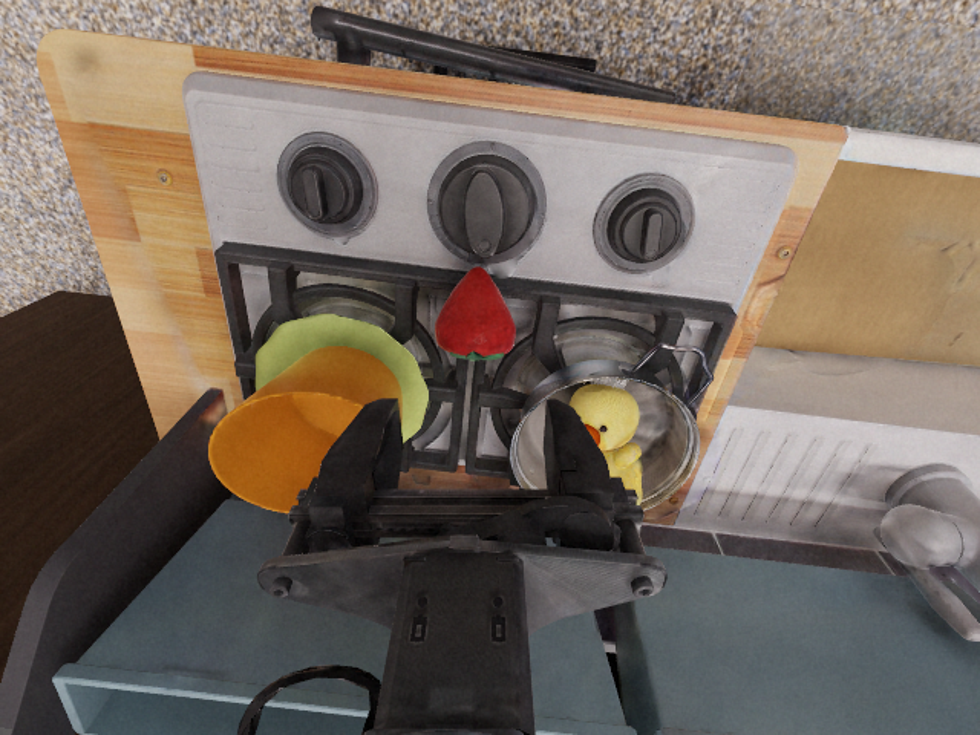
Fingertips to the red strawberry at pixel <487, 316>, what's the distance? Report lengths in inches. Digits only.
2.6
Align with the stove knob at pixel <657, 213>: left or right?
right
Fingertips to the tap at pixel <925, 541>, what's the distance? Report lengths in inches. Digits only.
11.8
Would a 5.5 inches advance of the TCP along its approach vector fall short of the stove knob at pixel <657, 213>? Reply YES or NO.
NO
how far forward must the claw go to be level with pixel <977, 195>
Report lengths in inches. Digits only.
7.6
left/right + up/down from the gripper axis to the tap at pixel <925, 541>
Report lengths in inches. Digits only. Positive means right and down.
[10.5, 4.9]
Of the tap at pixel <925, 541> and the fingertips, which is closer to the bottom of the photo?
the tap at pixel <925, 541>
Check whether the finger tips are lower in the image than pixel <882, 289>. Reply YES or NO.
YES
